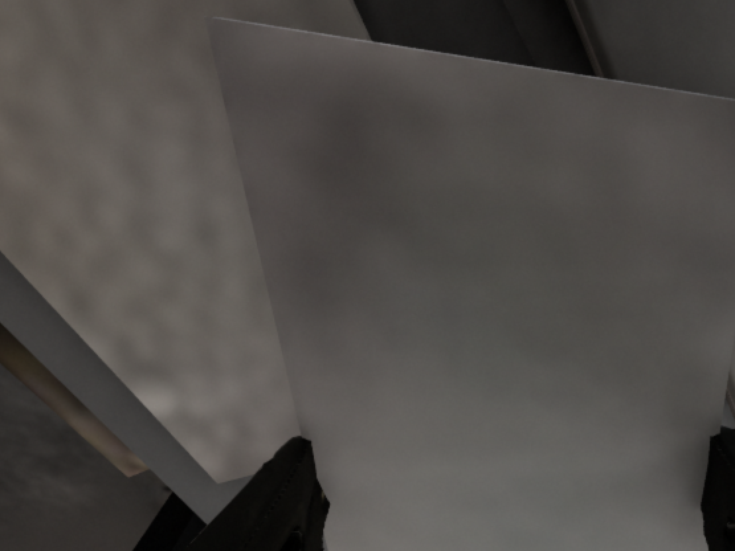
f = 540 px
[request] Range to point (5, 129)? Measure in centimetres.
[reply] 15.3 cm
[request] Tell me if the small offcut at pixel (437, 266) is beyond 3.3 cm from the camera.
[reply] yes
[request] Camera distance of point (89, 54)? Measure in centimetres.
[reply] 13.9 cm
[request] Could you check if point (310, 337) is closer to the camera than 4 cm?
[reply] no
